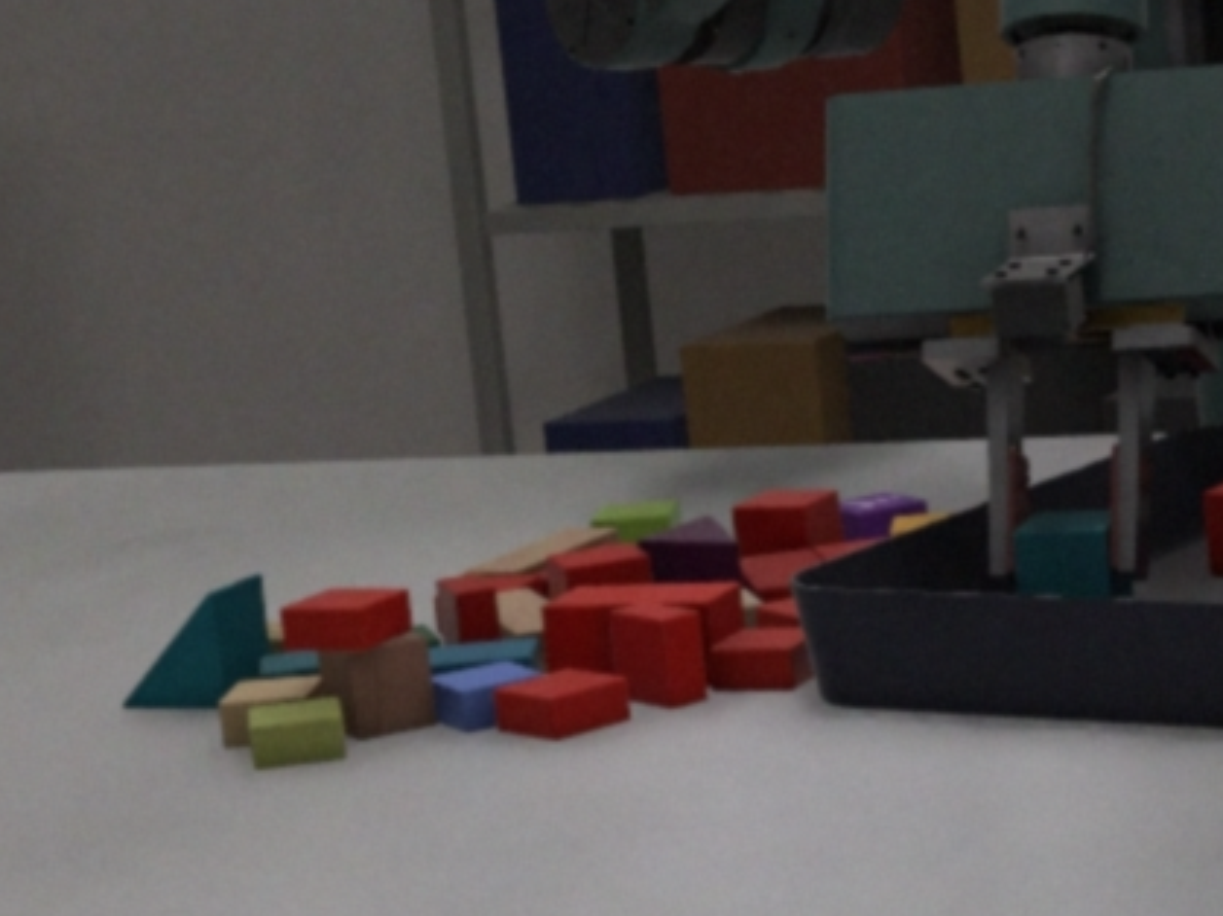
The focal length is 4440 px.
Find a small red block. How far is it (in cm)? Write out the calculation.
Location: (672, 651)
Edge pixels: (653, 604), (664, 708)
Span in the image = sqrt((664 - 653)**2 + (708 - 604)**2) = 105 px
Real span ~ 3.3 cm
Distance from the camera = focal length * real span / span in the image = 4440 * 3.3 / 105 = 139.5 cm
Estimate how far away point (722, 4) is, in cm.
165.7
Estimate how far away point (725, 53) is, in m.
1.694
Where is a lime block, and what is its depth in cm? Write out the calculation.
Location: (269, 745)
Edge pixels: (251, 739), (344, 727)
Span in the image = sqrt((344 - 251)**2 + (739 - 727)**2) = 94 px
Real span ~ 2.8 cm
Distance from the camera = focal length * real span / span in the image = 4440 * 2.8 / 94 = 132.3 cm
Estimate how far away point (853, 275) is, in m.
1.400
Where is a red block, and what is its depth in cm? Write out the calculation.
Location: (380, 616)
Edge pixels: (280, 619), (410, 619)
Span in the image = 410 - 280 = 130 px
Real span ~ 4.1 cm
Distance from the camera = focal length * real span / span in the image = 4440 * 4.1 / 130 = 140.0 cm
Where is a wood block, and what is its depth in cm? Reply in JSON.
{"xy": [398, 704], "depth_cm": 138.3}
